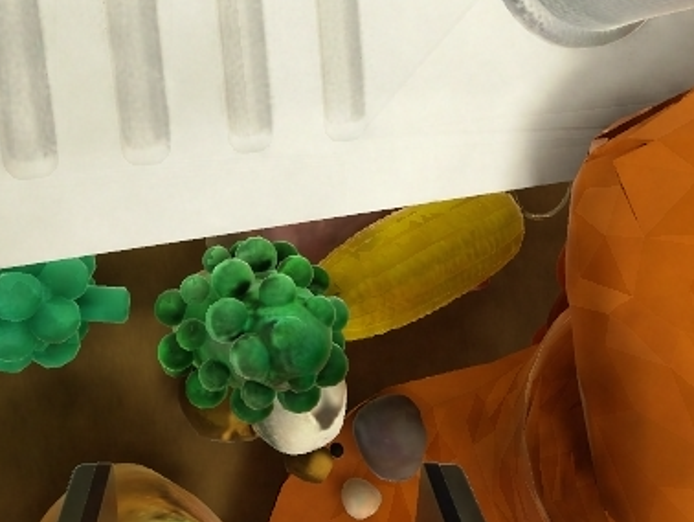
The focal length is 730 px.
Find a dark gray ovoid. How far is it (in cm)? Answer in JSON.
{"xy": [391, 416], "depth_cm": 20.1}
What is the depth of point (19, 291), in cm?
17.7
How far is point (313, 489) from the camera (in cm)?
21.8
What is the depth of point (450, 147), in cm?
13.9
